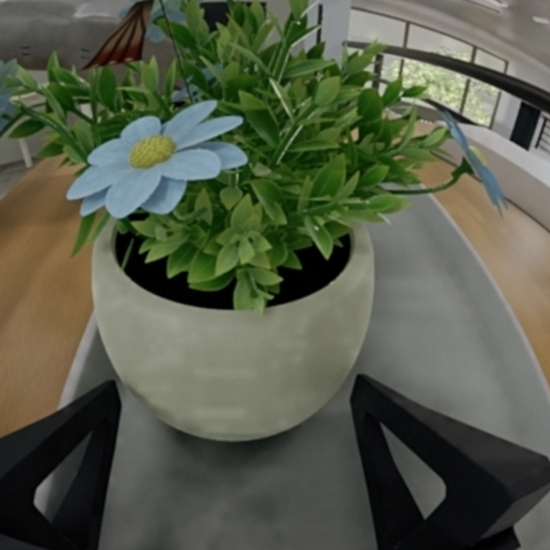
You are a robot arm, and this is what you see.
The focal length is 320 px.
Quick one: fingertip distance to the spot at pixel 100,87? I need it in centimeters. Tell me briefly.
The straight-line distance between the gripper tips and the spot at pixel 100,87 is 11.3cm.

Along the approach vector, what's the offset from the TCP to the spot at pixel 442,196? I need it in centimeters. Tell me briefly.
The approach-axis offset between the TCP and the spot at pixel 442,196 is 25.7cm.

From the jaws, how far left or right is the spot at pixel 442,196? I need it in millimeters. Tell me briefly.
The left/right gap between the gripper fingers and the spot at pixel 442,196 measures 258mm right.

